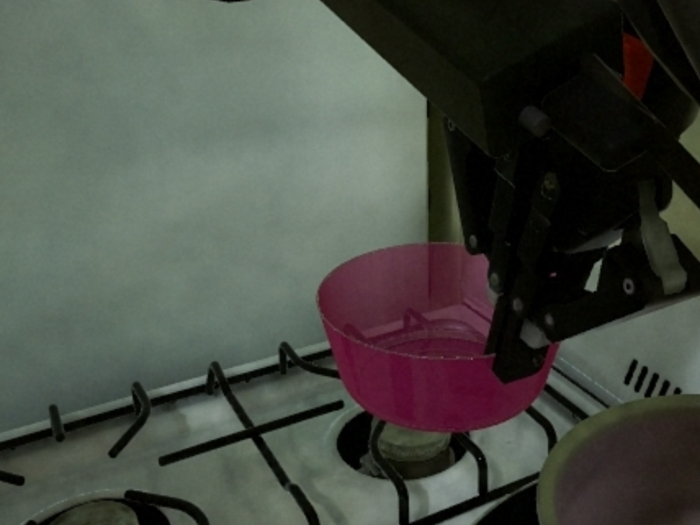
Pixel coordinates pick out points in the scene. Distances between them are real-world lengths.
Measured point to point, the spot at [290, 355] and the spot at [550, 252] are 15.9 inches apart.
From where the picture was taken, the spot at [574, 463] is about 16.0 inches away.
Looking at the spot at [640, 381] and the spot at [573, 169], the camera sits closer to the spot at [573, 169].
When the spot at [309, 51] and the spot at [550, 252] are compared by distance to the camera, the closer is the spot at [550, 252].
The photo places the spot at [275, 511] at a depth of 23.5 inches.
